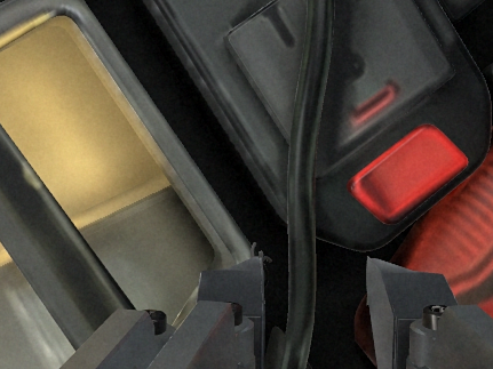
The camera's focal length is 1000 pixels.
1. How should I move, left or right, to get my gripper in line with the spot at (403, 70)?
right
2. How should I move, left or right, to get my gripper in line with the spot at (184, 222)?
left
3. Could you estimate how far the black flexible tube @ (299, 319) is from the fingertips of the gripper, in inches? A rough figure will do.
around 2 inches
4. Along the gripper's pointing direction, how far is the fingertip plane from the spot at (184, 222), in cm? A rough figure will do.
around 8 centimeters
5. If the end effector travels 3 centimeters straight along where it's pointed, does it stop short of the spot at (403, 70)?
yep
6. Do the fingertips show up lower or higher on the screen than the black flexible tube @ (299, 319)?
higher
